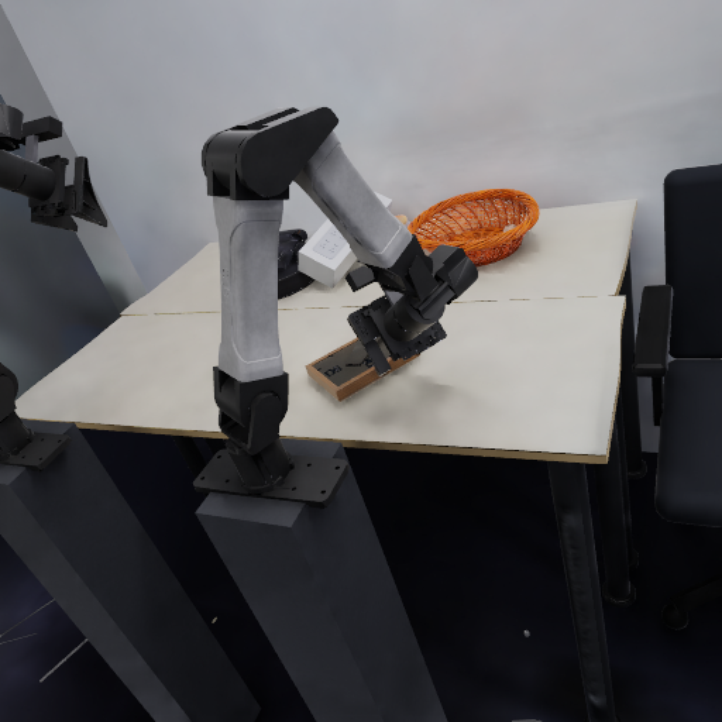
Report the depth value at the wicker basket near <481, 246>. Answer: 1.27m.
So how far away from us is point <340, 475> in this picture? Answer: 0.76m.
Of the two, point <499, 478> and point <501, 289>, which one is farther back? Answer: Point <499, 478>.
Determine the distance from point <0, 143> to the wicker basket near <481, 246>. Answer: 0.85m.
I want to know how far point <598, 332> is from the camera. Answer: 1.05m.
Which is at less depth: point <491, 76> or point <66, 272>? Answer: Point <491, 76>.
